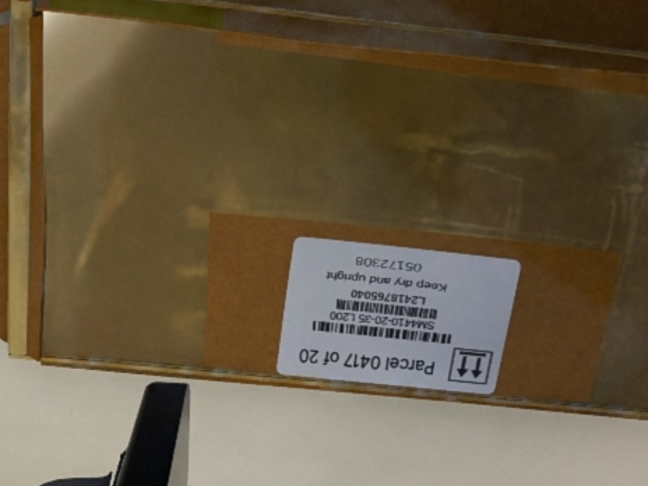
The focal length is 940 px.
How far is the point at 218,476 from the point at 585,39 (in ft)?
0.733

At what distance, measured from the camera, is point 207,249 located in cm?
30.7

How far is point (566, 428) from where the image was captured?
0.382 meters

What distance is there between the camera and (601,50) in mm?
292

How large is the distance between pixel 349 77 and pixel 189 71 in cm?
4.9

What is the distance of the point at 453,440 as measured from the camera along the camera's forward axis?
0.383 m

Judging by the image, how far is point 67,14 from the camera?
28.2cm

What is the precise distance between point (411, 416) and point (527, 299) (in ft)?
0.293

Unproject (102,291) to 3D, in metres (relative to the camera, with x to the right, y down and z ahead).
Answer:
(-0.073, 0.016, 0.312)

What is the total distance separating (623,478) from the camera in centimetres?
39.0

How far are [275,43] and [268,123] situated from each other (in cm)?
2.5

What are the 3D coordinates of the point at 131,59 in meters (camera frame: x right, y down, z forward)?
(-0.058, -0.056, 0.287)

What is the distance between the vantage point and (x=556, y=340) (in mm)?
320

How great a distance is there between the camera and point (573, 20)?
0.980ft
